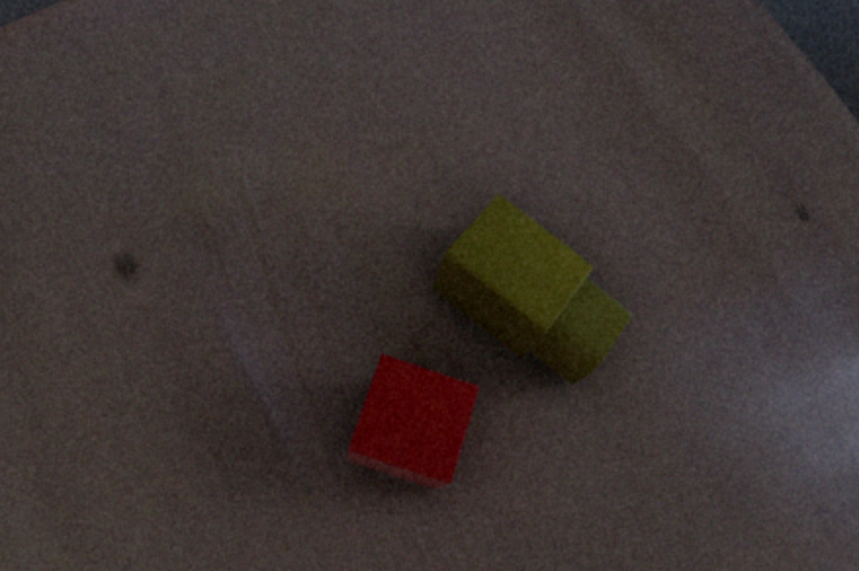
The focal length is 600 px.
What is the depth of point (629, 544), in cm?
19.1
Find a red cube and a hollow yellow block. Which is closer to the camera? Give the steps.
Red cube: at (411, 421), depth ≈ 16.7 cm
Hollow yellow block: at (505, 245), depth ≈ 19.4 cm
Depths: 16.7 < 19.4
Closer to the camera: red cube
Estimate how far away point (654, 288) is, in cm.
23.5
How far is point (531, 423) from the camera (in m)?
0.204
